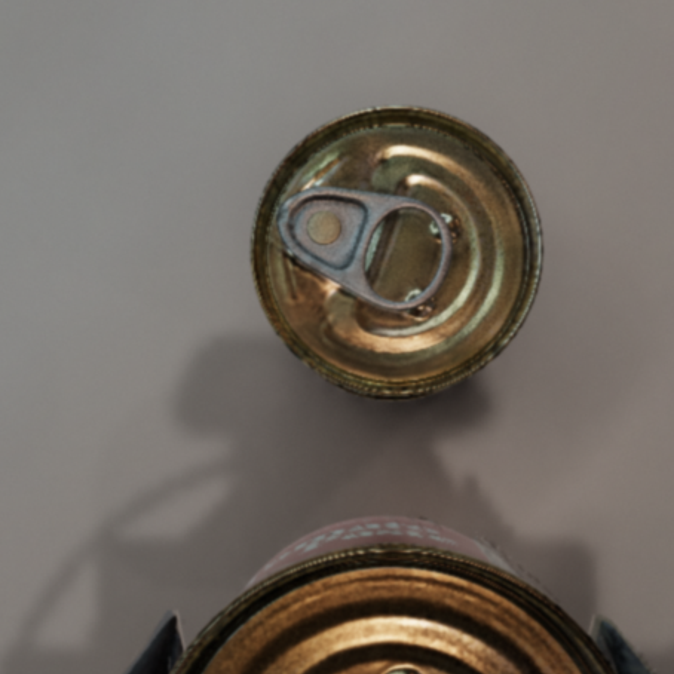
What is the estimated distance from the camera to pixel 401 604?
8.4cm

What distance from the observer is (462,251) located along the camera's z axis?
0.151m

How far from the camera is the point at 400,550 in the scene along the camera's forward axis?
0.081m

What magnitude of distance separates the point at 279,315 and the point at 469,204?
42mm

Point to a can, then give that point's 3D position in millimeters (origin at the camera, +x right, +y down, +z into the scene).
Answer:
(434,264), at (19, -14, 151)

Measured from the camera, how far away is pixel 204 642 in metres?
0.081

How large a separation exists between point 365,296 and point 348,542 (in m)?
0.064

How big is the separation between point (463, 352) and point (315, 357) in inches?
1.10

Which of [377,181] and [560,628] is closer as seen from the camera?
[560,628]

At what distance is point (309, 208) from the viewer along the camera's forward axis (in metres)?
0.152

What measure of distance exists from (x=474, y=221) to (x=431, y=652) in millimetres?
89

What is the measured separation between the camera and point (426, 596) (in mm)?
84

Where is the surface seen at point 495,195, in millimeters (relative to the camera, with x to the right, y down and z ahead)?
(30, -27, 152)

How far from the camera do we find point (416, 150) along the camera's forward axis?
0.153 m

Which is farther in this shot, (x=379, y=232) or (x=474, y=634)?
(x=379, y=232)

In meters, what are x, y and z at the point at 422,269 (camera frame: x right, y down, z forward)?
(0.016, -0.013, 0.151)

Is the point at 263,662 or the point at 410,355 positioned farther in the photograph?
the point at 410,355

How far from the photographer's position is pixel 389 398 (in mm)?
181
